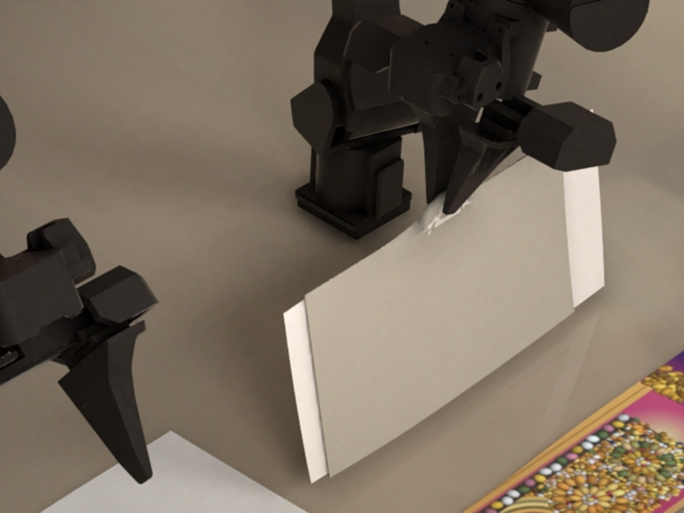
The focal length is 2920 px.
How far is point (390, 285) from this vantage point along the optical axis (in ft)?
6.259

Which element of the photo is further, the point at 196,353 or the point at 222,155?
the point at 222,155

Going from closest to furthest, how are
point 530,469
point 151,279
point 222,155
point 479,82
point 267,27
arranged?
point 479,82 → point 530,469 → point 151,279 → point 222,155 → point 267,27

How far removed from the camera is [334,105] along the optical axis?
207.9cm

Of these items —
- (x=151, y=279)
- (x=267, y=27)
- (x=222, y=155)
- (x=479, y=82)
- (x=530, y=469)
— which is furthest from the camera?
(x=267, y=27)

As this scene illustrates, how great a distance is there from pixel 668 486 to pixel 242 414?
0.291m

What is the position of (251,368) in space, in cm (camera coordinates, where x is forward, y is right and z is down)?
(202.6, -6.3, 7.8)

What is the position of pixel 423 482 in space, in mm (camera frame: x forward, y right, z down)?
(1935, 54, 149)

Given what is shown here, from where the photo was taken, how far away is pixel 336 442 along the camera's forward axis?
74.96 inches

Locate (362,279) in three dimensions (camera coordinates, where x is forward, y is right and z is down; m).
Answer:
(1.885, 0.013, 0.015)

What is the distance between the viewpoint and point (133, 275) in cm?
148.7

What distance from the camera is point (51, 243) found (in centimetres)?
141.8

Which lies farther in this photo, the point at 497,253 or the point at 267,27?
the point at 267,27

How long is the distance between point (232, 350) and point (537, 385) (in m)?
0.214

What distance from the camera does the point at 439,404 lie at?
1.977m

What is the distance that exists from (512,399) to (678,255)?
0.222 metres

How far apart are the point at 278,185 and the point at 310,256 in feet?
0.310

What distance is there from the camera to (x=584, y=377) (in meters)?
2.034

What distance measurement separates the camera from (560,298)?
80.83 inches

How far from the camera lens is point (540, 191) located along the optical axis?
2.008m

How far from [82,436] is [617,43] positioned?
0.457 meters

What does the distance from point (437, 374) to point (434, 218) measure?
120mm
